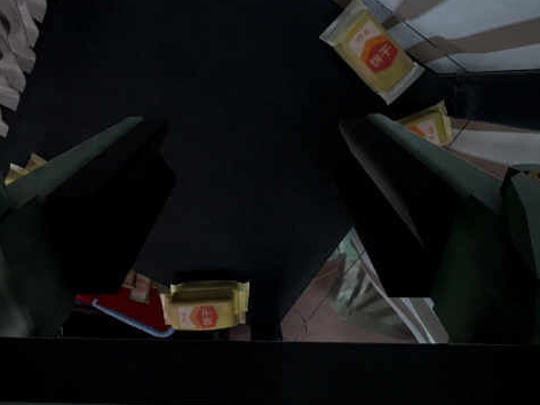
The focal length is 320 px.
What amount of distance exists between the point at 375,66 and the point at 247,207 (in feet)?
0.606

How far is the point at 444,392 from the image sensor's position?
0.024 m

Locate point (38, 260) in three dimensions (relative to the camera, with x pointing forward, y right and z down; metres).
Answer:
(0.048, -0.036, 0.009)

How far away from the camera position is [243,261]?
0.376 metres

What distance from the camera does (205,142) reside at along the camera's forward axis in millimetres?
323

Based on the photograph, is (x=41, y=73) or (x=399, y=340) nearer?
(x=41, y=73)

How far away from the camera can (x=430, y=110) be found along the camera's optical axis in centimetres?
31.7

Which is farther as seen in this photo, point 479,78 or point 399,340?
point 399,340

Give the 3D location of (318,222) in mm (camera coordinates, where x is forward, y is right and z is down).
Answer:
(366, 53, 21)

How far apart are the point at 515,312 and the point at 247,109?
0.965ft

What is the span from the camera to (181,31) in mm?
284

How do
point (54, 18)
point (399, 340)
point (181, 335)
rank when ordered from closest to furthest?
point (54, 18)
point (181, 335)
point (399, 340)

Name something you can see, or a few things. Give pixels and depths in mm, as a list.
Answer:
- yellow snack packet (187, 285): 369 mm

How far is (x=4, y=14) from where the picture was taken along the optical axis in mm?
232

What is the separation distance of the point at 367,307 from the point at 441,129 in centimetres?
73.0

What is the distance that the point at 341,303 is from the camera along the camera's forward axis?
0.932 metres

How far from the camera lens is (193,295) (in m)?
0.345
